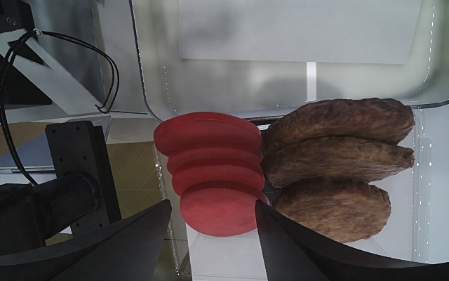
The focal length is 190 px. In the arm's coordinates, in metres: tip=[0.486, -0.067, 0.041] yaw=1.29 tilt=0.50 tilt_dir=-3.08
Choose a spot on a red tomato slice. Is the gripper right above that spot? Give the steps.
Red tomato slice: pixel (220, 173)
Spot straight below the gripper: (221, 187)
Gap right in the picture ≈ 0.000 m
Gap up in the picture ≈ 0.012 m
Picture right, in the arm's axes = (cos(yaw), sin(yaw)) = (cos(1.29), sin(1.29)) = (0.277, 0.961)
Picture up, in the arm's axes = (-sin(yaw), cos(yaw)) = (-0.961, 0.277)
Move = gap right × picture right + gap up × picture up = 0.000 × (0.277, 0.961) + 0.012 × (-0.961, 0.277) = (-0.012, 0.003) m
Target = tip + move = (0.486, -0.067) + (-0.012, 0.003) = (0.474, -0.064) m
Distance to move = √((-0.012)² + 0.003²) = 0.012 m
Lined up (within 0.02 m)? 0.012 < 0.02, so yes
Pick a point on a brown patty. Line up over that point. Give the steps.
Brown patty: pixel (355, 164)
Spot straight below the gripper: (221, 187)
Gap right in the picture ≈ 0.086 m
Gap up in the picture ≈ 0.031 m
Picture right, in the arm's axes = (cos(yaw), sin(yaw)) = (cos(1.29), sin(1.29)) = (0.277, 0.961)
Picture up, in the arm's axes = (-sin(yaw), cos(yaw)) = (-0.961, 0.277)
Move = gap right × picture right + gap up × picture up = 0.086 × (0.277, 0.961) + 0.031 × (-0.961, 0.277) = (-0.006, 0.091) m
Target = tip + move = (0.486, -0.067) + (-0.006, 0.091) = (0.480, 0.024) m
Distance to move = √((-0.006)² + 0.091²) = 0.091 m
Lined up before moving (within 0.02 m)? 0.091 ≥ 0.02, so no
